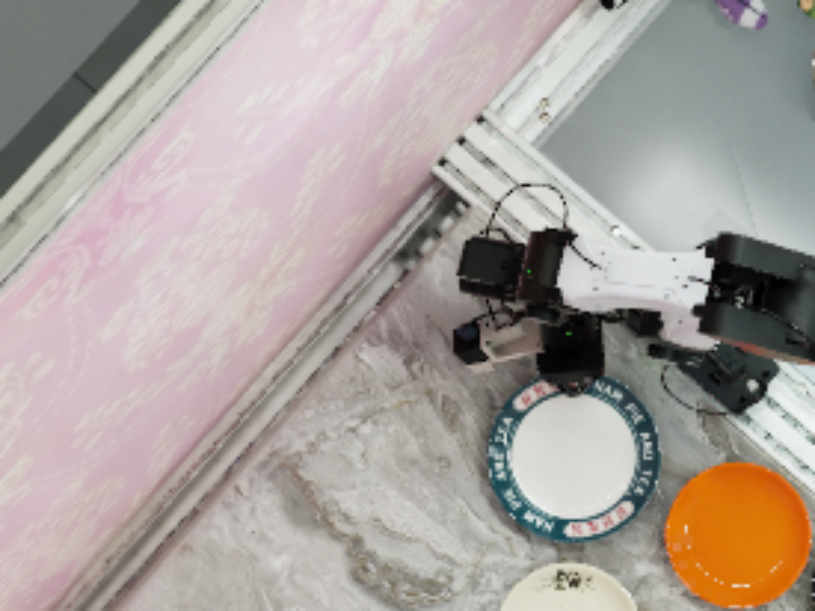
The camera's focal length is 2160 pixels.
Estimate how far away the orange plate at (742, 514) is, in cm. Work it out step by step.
Physical span ≈ 15.3 cm
Edges: (663, 535), (811, 535)
Span in the image = 811 - 663 = 148 px
Depth = focal length * physical span / span in the image = 2160 * 15.3 / 148 = 223.3 cm
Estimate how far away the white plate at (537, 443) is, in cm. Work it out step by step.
Physical span ≈ 18.0 cm
Edges: (486, 459), (660, 459)
Span in the image = 660 - 486 = 174 px
Depth = focal length * physical span / span in the image = 2160 * 18.0 / 174 = 223.4 cm
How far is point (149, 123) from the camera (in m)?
1.269
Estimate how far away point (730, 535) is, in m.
2.245
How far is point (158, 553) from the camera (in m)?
2.259
